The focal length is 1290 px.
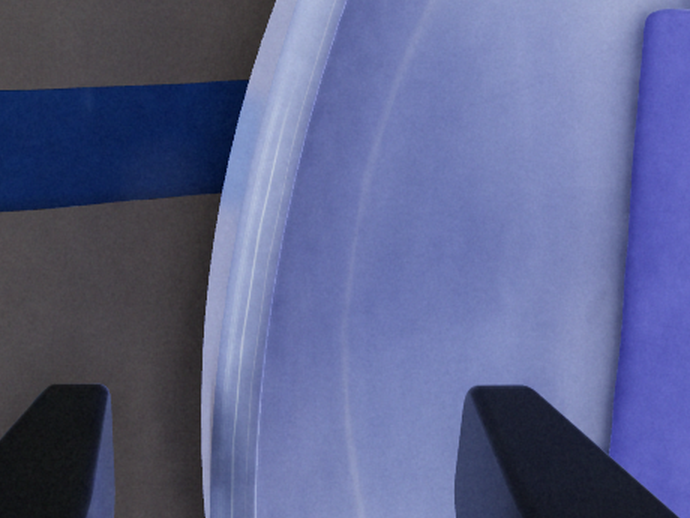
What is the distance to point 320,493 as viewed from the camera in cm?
13.2

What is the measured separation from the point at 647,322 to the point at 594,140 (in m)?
0.020

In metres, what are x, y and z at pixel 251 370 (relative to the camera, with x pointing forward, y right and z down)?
(0.089, -0.006, 0.008)

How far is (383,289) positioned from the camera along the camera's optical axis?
0.434 ft

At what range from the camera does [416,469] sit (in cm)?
13.9

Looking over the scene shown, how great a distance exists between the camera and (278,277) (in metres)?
0.121

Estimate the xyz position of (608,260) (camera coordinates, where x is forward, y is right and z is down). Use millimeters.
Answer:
(147, 29, 0)

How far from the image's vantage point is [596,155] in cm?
14.3

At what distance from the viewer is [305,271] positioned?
0.410ft

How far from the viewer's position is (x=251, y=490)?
3.60 inches

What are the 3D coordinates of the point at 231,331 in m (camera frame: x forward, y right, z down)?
(0.088, -0.008, 0.005)

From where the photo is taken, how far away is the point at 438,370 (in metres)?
0.138

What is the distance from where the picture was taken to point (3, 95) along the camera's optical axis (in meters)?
0.110
